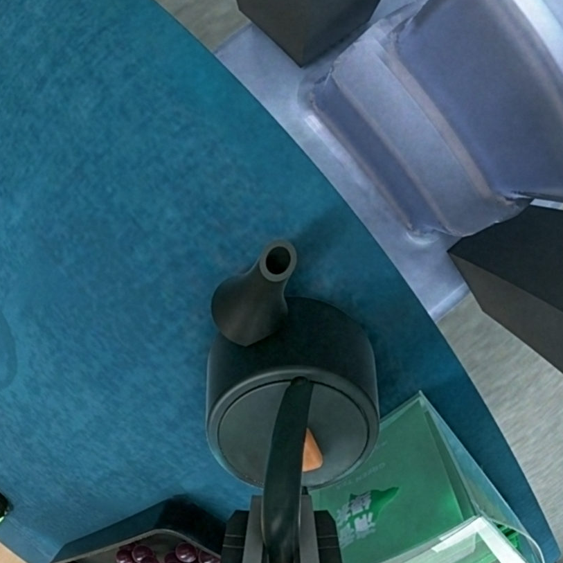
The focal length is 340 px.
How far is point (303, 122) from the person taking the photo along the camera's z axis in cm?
45.4

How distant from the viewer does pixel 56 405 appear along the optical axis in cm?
20.1

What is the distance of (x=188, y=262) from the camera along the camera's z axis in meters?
0.170

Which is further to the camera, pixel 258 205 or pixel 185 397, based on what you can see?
pixel 185 397

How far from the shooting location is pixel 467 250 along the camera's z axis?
45.5cm

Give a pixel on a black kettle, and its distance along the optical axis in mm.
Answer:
(273, 338), 142 mm

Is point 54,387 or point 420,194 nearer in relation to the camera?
point 54,387

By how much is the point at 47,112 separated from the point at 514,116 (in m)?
0.312

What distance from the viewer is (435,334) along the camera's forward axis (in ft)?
0.592

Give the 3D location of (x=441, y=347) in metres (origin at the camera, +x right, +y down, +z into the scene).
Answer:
(0.094, 0.038, 0.183)

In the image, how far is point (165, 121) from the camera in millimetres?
150

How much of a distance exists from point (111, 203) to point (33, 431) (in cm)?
20.7

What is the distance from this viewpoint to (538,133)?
0.591 ft

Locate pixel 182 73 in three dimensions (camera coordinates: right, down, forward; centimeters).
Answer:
(-4.9, -10.4, 14.3)

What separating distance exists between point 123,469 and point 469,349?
107.4cm

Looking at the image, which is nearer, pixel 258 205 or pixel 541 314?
pixel 258 205

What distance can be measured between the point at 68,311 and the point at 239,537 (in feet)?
0.534

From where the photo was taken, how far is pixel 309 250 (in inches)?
6.61
